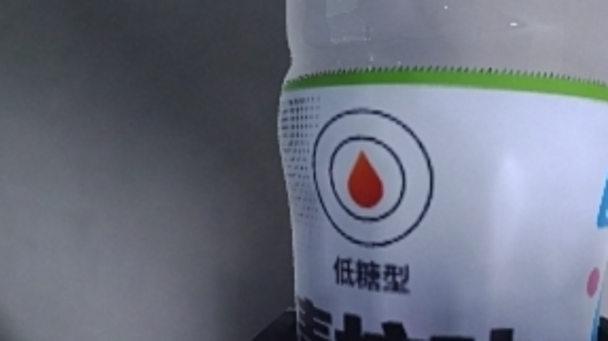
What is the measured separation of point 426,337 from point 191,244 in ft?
0.396

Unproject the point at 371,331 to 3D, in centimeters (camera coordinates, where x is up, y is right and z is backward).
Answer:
(-2.5, 1.1, -8.2)

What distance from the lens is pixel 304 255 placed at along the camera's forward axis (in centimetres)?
9.5

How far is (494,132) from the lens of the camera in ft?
0.233

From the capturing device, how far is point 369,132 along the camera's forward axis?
7.8 centimetres

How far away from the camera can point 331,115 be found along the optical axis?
0.270 feet

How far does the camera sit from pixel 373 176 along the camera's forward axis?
7.8cm

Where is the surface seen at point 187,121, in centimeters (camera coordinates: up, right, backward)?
(1.5, -3.5, -18.6)

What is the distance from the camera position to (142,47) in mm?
189

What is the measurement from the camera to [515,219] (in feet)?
0.240

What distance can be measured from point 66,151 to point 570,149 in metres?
0.167

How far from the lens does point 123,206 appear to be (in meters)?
0.192

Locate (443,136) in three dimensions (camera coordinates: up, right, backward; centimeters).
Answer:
(0.5, 2.0, -7.3)

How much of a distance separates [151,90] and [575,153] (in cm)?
14.6

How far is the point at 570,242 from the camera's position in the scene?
0.249 ft
